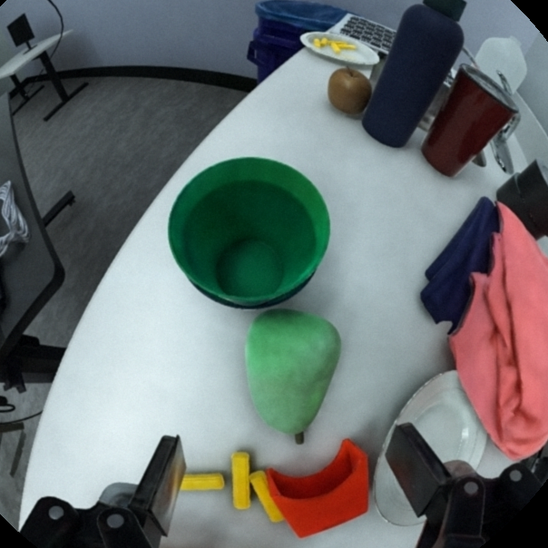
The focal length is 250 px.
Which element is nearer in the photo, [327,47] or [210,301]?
[210,301]

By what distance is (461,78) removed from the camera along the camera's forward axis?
0.524 feet

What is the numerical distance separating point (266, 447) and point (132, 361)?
0.13 meters

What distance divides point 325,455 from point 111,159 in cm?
180.8

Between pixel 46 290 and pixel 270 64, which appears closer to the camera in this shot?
pixel 46 290

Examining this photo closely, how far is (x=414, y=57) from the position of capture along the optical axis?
0.16 metres

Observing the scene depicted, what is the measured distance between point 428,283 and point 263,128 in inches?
10.02

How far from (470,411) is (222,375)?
0.25 m

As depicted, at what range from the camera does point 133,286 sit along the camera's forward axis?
194 mm

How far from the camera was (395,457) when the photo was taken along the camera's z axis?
7.5 centimetres

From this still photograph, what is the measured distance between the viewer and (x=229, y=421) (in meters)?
0.17

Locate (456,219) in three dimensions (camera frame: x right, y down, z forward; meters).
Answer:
(0.234, -0.066, 0.255)

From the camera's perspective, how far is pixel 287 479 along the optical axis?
0.506 feet

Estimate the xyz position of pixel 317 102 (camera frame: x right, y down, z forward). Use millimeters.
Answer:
(66, -247, 298)

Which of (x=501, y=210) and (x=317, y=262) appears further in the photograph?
(x=501, y=210)

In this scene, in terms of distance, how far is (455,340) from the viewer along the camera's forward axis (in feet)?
0.55

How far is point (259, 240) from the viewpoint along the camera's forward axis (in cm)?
19.5
